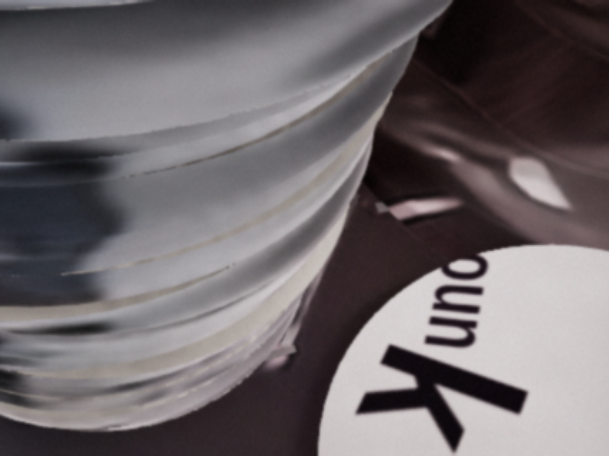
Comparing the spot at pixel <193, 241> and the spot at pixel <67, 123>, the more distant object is the spot at pixel <193, 241>.
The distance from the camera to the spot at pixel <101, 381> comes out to 161 mm.
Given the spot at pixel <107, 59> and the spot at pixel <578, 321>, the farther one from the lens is the spot at pixel <578, 321>.
